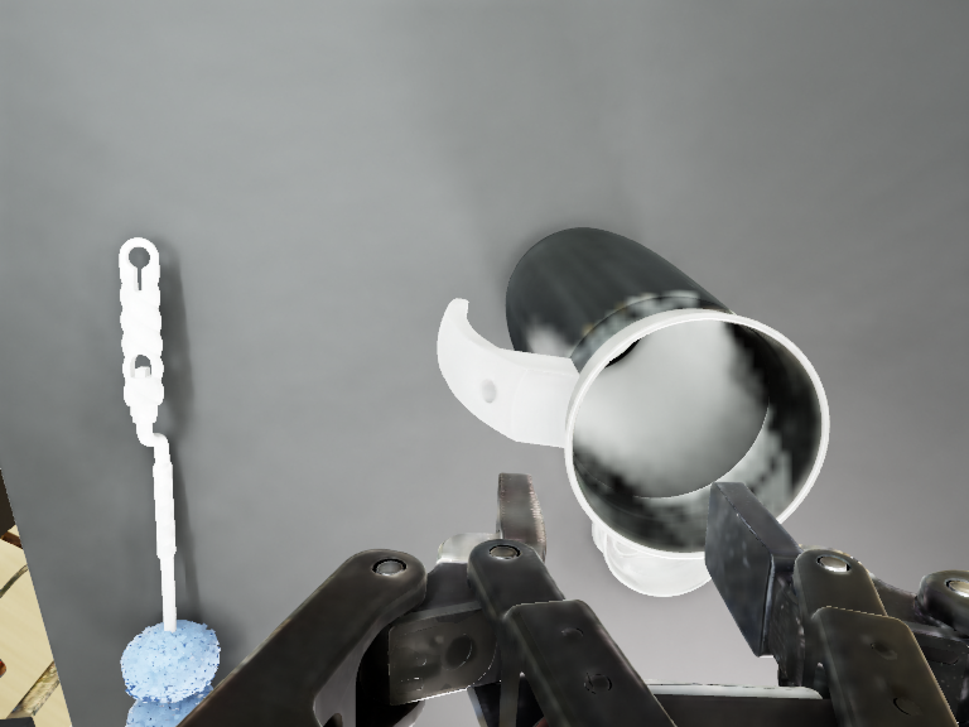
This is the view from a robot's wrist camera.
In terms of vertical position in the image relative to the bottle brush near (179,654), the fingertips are further up.
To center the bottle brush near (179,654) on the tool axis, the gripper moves 22.5 cm to the left and 21.2 cm down.
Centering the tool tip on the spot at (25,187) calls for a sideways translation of 29.8 cm to the left.
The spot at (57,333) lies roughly 40.1 cm from the fingertips.
